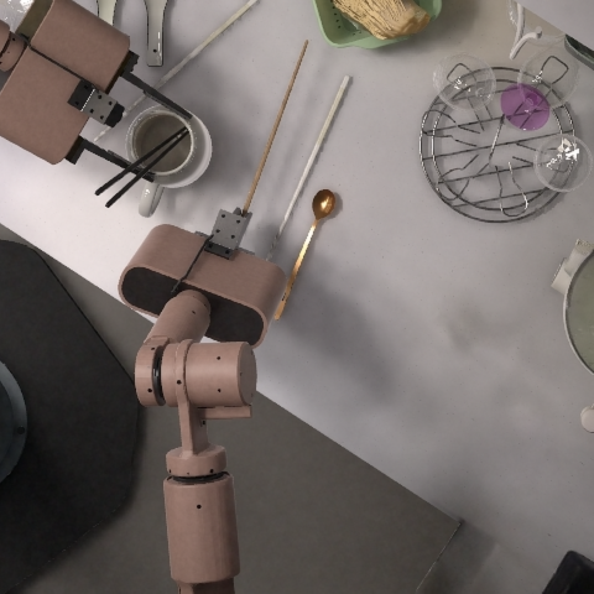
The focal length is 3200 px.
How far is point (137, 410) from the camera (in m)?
4.122
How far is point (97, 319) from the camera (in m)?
4.163
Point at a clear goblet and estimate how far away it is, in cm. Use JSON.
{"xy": [463, 73], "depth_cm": 322.2}
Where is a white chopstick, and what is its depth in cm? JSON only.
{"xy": [339, 95], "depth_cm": 330.9}
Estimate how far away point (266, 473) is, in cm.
413.8
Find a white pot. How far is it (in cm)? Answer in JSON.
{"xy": [582, 253], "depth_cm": 312.6}
